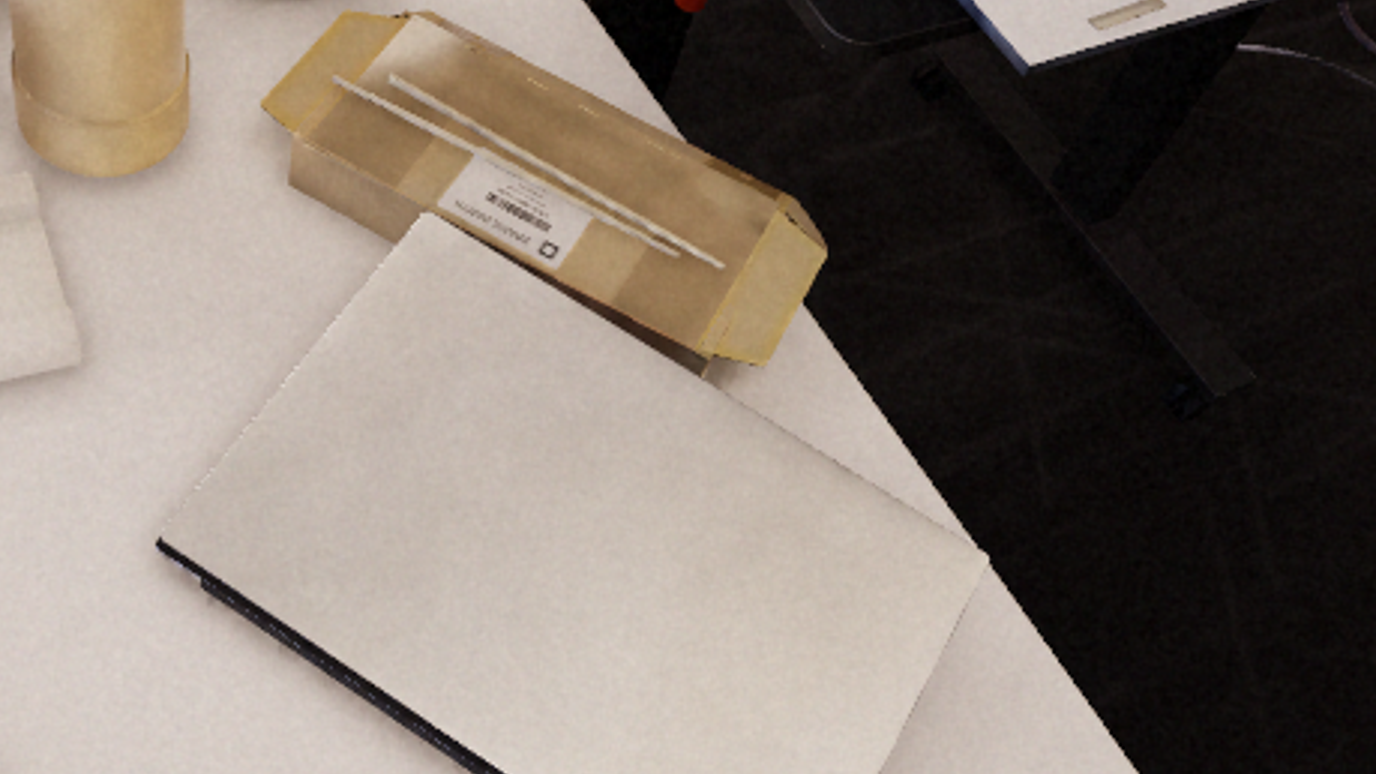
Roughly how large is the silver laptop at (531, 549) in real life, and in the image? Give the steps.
True size: about 34.2 cm
Opposite edges: (276, 392), (884, 766)
Size in pixels = sqrt((884 - 276)^2 + (766 - 392)^2) = 714 px
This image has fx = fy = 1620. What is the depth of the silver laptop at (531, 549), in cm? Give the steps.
Distance from the camera = focal length * true size / size in pixels = 1620 * 34.2 / 714 = 77.6 cm
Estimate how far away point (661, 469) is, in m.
0.81
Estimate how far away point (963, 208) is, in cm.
207.6
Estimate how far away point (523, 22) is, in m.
1.04
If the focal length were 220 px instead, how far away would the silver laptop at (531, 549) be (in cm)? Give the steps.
Distance from the camera = focal length * true size / size in pixels = 220 * 34.2 / 714 = 10.5 cm
